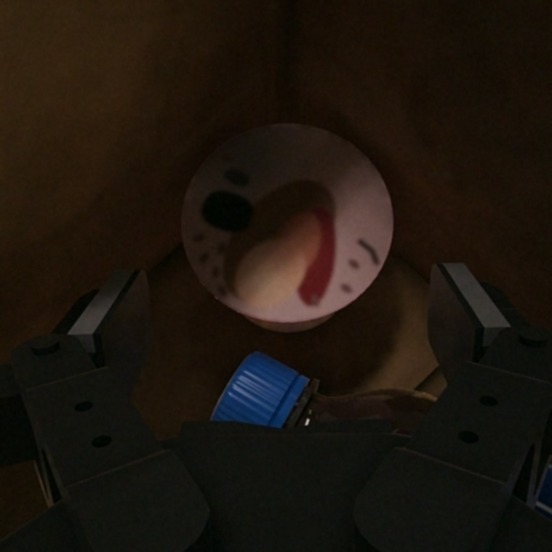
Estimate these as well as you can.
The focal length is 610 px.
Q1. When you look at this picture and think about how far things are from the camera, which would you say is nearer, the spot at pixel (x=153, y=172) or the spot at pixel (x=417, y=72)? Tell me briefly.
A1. Closer: the spot at pixel (x=417, y=72)

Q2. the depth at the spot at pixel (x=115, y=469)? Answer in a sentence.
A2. The spot at pixel (x=115, y=469) sits about 6.8 cm away.

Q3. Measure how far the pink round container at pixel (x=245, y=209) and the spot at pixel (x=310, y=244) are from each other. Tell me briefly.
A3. Best guess: 2.2 cm.

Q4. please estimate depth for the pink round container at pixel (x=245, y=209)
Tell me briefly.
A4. Maybe 17.6 cm.

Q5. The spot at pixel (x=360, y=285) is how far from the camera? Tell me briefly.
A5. Maybe 16.9 cm.

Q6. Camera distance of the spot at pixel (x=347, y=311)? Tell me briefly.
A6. 22.0 cm or so.

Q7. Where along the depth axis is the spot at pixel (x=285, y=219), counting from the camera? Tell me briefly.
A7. Depth: 17.5 cm.

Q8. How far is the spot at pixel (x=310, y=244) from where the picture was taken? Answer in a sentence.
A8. The spot at pixel (x=310, y=244) sits about 17.2 cm away.

